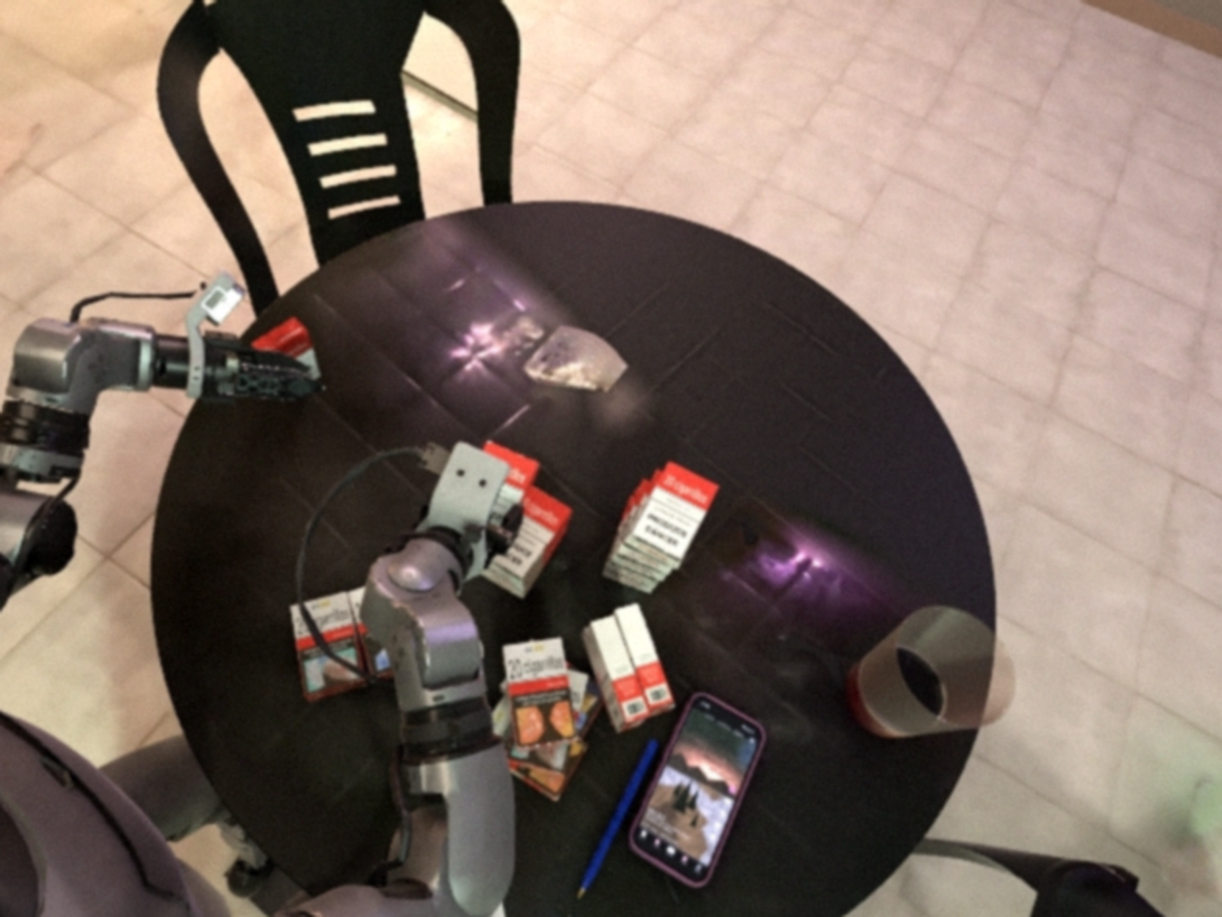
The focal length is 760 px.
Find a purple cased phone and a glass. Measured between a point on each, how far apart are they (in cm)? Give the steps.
Purple cased phone: at (697, 784), depth ≈ 71.0 cm
Glass: at (960, 683), depth ≈ 71.7 cm
Gap in the image plane ≈ 26.6 cm
Depth gap = 71.7 - 71.0 = 0.7 cm
Distance = √(gap in the image plane² + depth gap²) = √(26.6² + 0.7²) = 26.6 cm
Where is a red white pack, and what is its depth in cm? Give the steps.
Pixel: (613, 672)
Edge pixels: (597, 620), (634, 727)
Size in pixels = √((634 - 597)² + (727 - 620)²) = 113 px
Physical size ≈ 9.6 cm
Depth = focal length · physical size / size in pixels = 760 · 9.6 / 113 = 64.6 cm
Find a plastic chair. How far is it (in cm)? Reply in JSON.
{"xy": [354, 53], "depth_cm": 110.3}
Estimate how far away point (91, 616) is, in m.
1.485
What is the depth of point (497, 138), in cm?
120.4
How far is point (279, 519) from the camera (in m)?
0.814
